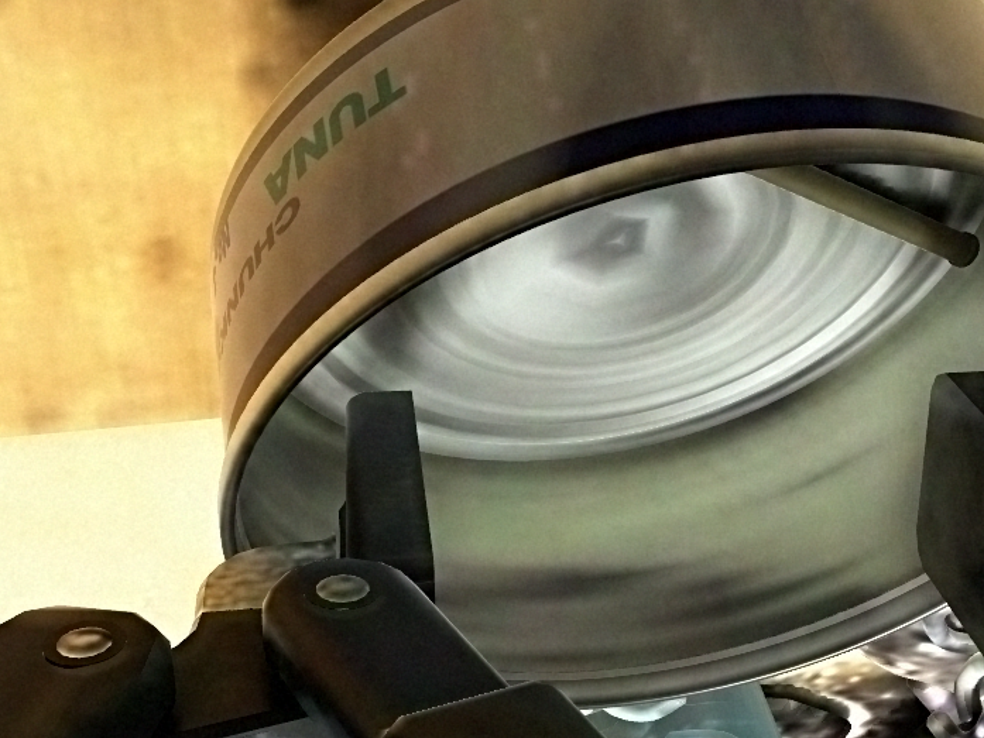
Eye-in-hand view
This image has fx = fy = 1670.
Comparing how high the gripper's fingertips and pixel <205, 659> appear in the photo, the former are higher.
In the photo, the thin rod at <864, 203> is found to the right of the gripper.
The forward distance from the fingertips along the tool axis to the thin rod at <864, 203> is 5 mm.
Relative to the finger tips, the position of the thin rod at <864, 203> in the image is higher.
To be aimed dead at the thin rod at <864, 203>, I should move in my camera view up.
